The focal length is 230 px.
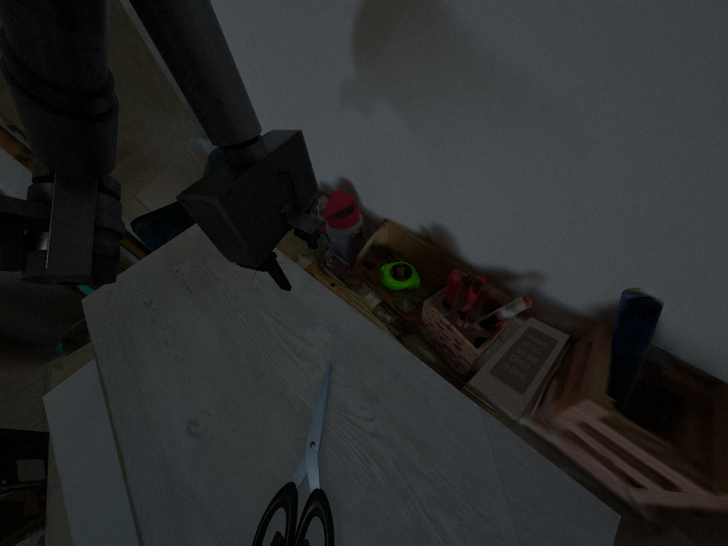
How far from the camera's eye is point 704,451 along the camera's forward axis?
0.589ft

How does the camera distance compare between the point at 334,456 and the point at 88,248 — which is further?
the point at 88,248

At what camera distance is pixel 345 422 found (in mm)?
258

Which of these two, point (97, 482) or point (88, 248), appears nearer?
point (88, 248)

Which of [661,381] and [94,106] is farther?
[661,381]

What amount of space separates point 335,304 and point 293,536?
23.7 cm

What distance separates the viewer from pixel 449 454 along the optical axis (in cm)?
22.6

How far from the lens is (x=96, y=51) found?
158 mm

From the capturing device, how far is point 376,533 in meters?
0.205

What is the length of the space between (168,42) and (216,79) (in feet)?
0.097

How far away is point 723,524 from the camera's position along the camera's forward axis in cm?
18.4

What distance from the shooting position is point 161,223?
33.10 inches

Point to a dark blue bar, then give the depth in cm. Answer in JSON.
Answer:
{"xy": [631, 354], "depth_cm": 20.1}

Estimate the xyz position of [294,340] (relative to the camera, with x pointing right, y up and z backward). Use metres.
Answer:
(-0.098, -0.097, -0.327)

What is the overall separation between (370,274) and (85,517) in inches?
19.15

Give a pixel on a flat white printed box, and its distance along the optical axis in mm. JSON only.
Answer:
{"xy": [504, 378], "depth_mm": 267}

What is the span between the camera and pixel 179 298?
16.43 inches

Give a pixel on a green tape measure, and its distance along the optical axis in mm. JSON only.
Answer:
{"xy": [404, 273], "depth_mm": 413}

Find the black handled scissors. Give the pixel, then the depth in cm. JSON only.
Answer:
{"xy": [317, 501], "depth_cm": 21.0}

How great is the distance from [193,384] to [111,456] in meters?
0.142

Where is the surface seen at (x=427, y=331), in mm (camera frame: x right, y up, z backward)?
(96, -89, -349)
